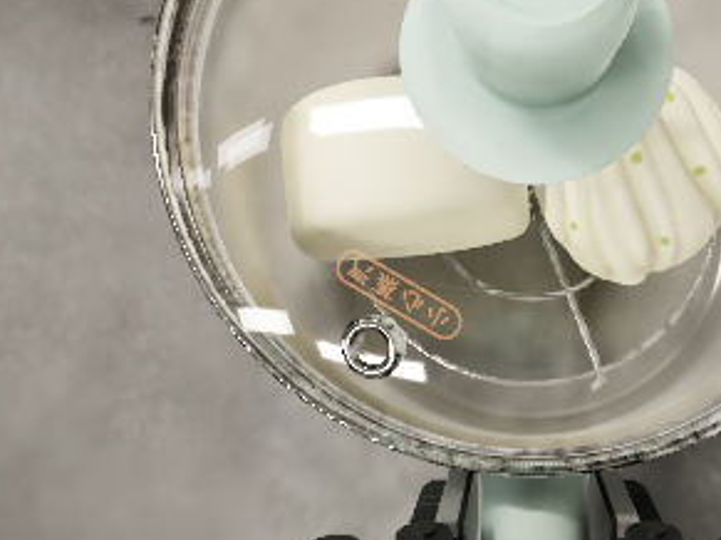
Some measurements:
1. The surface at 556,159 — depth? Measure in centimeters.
12 cm, roughly.
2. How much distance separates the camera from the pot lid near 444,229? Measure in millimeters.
Estimated at 128 mm.
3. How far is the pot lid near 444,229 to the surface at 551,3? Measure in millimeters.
41 mm or so.
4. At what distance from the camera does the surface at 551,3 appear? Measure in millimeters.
103 mm.
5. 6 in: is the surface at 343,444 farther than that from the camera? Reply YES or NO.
YES.
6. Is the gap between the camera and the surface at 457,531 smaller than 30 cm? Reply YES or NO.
YES.
